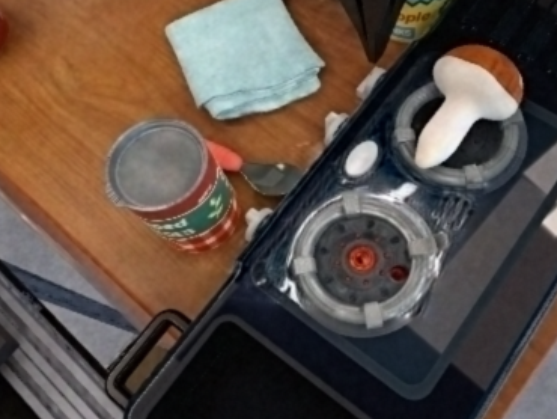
Between the folded light blue cloth at (228,47) and the spot at (298,189), the one more in the foreground is the spot at (298,189).
The depth of the spot at (173,288) is thirty-nine centimetres.
Of the spot at (175,125) and the spot at (104,219), the camera is closer to the spot at (175,125).
Comparing the spot at (152,48) and the spot at (331,143), the smaller distance from the camera belongs to the spot at (331,143).
Seen from the camera, the spot at (206,269) lies at a depth of thirty-nine centimetres.
